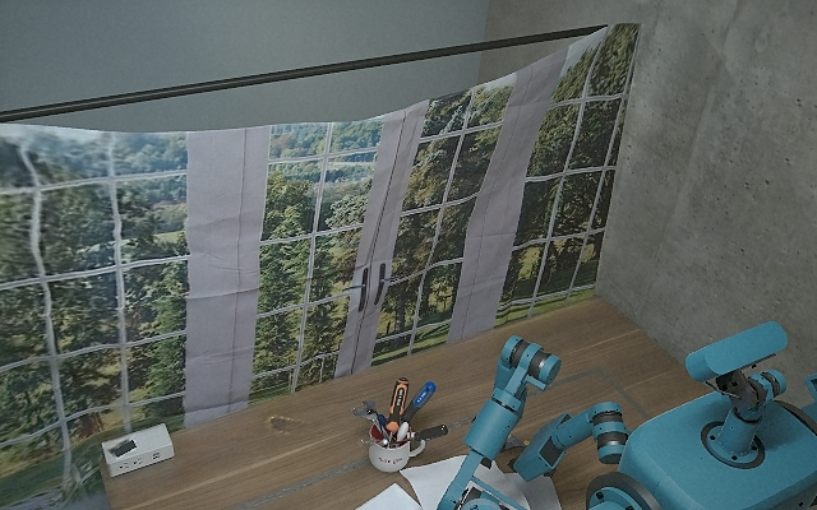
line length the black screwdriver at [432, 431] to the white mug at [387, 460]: 0.5 feet
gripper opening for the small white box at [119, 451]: 0.3 feet
